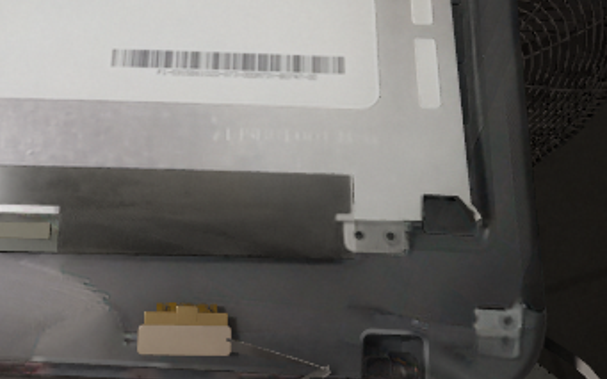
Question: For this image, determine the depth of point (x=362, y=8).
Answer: Approximately 175 millimeters.

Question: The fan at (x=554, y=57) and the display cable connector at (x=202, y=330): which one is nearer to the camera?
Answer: The display cable connector.

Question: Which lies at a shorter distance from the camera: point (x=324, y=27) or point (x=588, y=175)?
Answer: Point (x=324, y=27).

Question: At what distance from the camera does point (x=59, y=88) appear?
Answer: Approximately 155 millimeters.

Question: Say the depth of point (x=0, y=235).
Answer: Approximately 146 millimeters.

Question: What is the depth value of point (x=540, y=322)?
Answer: Approximately 173 millimeters.

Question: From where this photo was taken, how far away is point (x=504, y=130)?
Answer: Approximately 180 millimeters.

